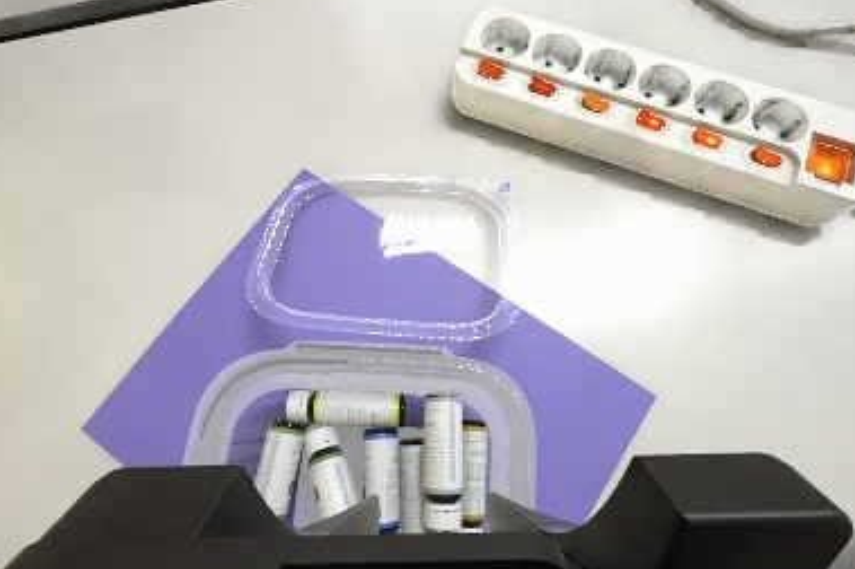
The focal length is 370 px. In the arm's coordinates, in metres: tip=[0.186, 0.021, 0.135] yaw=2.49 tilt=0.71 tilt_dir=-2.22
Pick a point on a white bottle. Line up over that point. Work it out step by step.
White bottle: at (474, 443)
Spot straight below the gripper: (432, 477)
Gap right in the picture: about 0.028 m
Gap up in the picture: about 0.018 m
Picture right, in the arm's axes = (cos(yaw), sin(yaw)) = (cos(2.49), sin(2.49)) = (-0.795, 0.606)
Picture up, in the arm's axes = (-sin(yaw), cos(yaw)) = (-0.606, -0.795)
Move = gap right * picture right + gap up * picture up = 0.028 * (-0.795, 0.606) + 0.018 * (-0.606, -0.795) = (-0.033, 0.003) m
Goal = tip + move = (0.186, 0.021) + (-0.033, 0.003) = (0.153, 0.024) m
Distance to move = sqrt((-0.033)^2 + 0.003^2) = 0.033 m
Lined up to begin with (within 0.02 m)? 0.033 >= 0.02, so no
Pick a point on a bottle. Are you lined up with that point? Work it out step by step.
Bottle: at (441, 407)
Spot straight below the gripper: (432, 477)
Gap right in the picture: about 0.007 m
Gap up in the picture: about 0.040 m
Picture right, in the arm's axes = (cos(yaw), sin(yaw)) = (cos(2.49), sin(2.49)) = (-0.795, 0.606)
Picture up, in the arm's axes = (-sin(yaw), cos(yaw)) = (-0.606, -0.795)
Move = gap right * picture right + gap up * picture up = 0.007 * (-0.795, 0.606) + 0.040 * (-0.606, -0.795) = (-0.030, -0.028) m
Goal = tip + move = (0.186, 0.021) + (-0.030, -0.028) = (0.156, -0.007) m
Distance to move = sqrt((-0.030)^2 + (-0.028)^2) = 0.041 m
Lined up (within 0.02 m)? 0.041 >= 0.02, so no
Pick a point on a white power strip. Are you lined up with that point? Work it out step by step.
White power strip: at (580, 111)
Spot straight below the gripper: (432, 477)
Gap right in the picture: about 0.122 m
Gap up in the picture: about 0.258 m
Picture right, in the arm's axes = (cos(yaw), sin(yaw)) = (cos(2.49), sin(2.49)) = (-0.795, 0.606)
Picture up, in the arm's axes = (-sin(yaw), cos(yaw)) = (-0.606, -0.795)
Move = gap right * picture right + gap up * picture up = 0.122 * (-0.795, 0.606) + 0.258 * (-0.606, -0.795) = (-0.253, -0.131) m
Goal = tip + move = (0.186, 0.021) + (-0.253, -0.131) = (-0.067, -0.110) m
Distance to move = sqrt((-0.253)^2 + (-0.131)^2) = 0.285 m
Lined up (within 0.02 m)? 0.285 >= 0.02, so no
